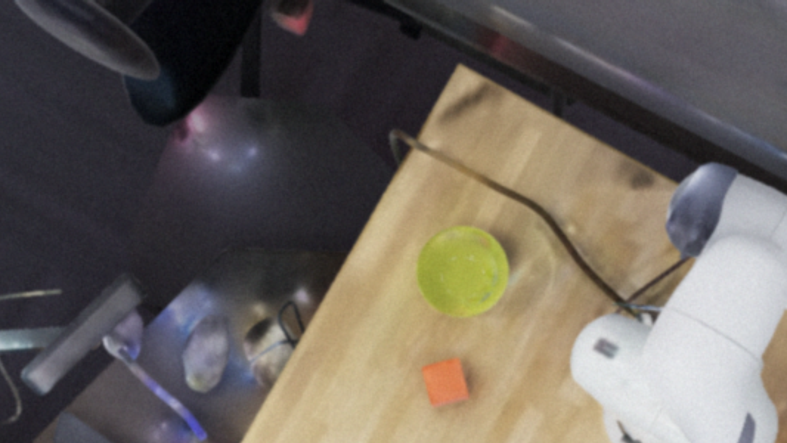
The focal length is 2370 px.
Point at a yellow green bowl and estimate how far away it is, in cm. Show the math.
Pixel: (448, 269)
Opposite edges: (416, 271), (509, 271)
Span in pixels = 509 − 416 = 93 px
True span ≈ 12.2 cm
Depth = focal length × true span ÷ span in pixels = 2370 × 12.2 ÷ 93 = 310.9 cm
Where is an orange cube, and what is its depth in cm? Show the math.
Pixel: (452, 389)
Opposite edges: (440, 361), (450, 403)
Span in pixels = √((450 − 440)² + (403 − 361)²) = 43 px
True span ≈ 5.6 cm
Depth = focal length × true span ÷ span in pixels = 2370 × 5.6 ÷ 43 = 308.7 cm
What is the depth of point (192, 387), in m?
3.38
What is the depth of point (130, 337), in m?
3.36
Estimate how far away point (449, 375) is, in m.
3.12
